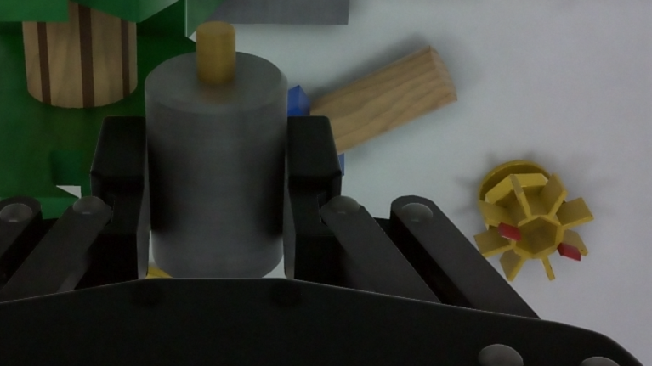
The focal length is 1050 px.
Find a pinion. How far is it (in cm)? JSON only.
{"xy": [526, 205], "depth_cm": 32.9}
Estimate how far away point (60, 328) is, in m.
0.12
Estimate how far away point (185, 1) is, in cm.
24.9
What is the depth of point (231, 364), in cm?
11.0
